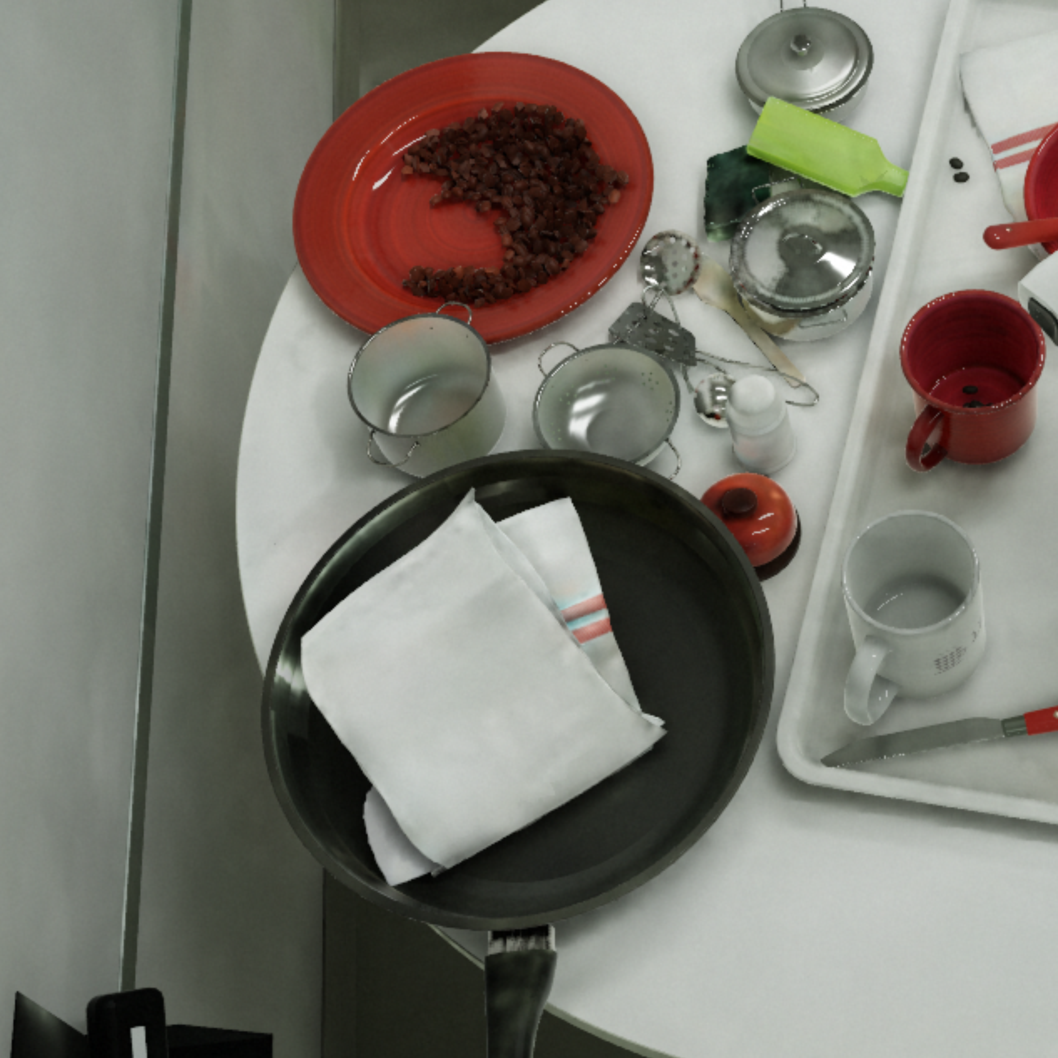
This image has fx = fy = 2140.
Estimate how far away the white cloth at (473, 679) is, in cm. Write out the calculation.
Real span: about 18.0 cm
Opposite edges: (418, 545), (532, 823)
Apparent span = sqrt((532 - 418)^2 + (823 - 545)^2) = 300 px
Depth = focal length * real span / apparent span = 2140 * 18.0 / 300 = 128.4 cm
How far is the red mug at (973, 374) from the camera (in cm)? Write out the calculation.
Real span: about 11.3 cm
Opposite edges: (969, 289), (978, 464)
Apparent span = sqrt((978 - 969)^2 + (464 - 289)^2) = 175 px
Depth = focal length * real span / apparent span = 2140 * 11.3 / 175 = 138.2 cm
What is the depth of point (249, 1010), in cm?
170.5
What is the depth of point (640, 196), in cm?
150.6
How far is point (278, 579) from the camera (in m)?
1.405
